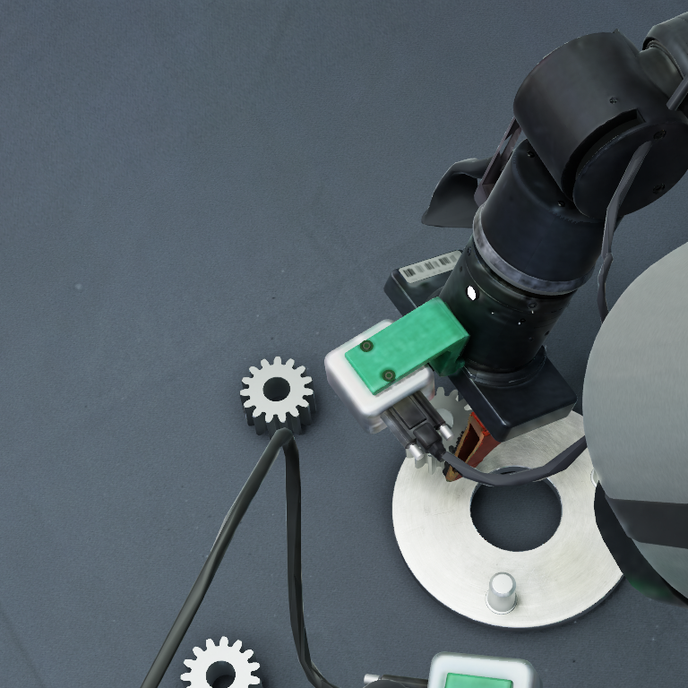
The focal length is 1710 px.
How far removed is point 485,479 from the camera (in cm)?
80.5

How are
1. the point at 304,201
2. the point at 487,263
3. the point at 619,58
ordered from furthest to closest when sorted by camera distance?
the point at 304,201 → the point at 487,263 → the point at 619,58

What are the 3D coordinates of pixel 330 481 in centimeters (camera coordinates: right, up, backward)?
(-0.8, -7.8, -97.1)

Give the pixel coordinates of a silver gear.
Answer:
[298,406]

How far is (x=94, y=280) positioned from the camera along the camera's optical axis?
40.94 inches

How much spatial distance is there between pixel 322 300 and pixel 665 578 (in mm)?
694

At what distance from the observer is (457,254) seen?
909mm

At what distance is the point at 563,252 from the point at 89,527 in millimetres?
334

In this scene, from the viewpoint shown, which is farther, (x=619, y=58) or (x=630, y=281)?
(x=630, y=281)

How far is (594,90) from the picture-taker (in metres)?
0.744

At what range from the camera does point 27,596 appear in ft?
3.112

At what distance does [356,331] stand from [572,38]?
253mm

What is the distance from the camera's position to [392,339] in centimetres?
83.4

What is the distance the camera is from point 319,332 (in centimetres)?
101.6

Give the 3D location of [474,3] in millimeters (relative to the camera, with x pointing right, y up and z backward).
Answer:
(85, 223, -1123)

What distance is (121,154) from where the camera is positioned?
1082 millimetres

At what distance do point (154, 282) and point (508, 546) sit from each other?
0.884 ft

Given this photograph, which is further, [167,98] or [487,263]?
[167,98]
